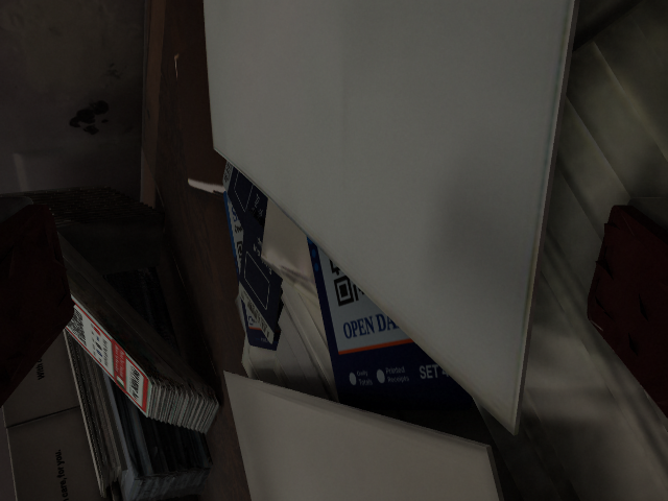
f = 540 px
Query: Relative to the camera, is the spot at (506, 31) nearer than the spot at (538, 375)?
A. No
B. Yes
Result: B
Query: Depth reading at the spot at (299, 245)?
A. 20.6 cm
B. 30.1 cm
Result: A
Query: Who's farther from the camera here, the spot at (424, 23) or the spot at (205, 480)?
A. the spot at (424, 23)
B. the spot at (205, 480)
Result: B
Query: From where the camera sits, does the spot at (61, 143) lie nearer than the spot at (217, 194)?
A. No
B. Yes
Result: A
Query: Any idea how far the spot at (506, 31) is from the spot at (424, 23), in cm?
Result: 2.0 cm
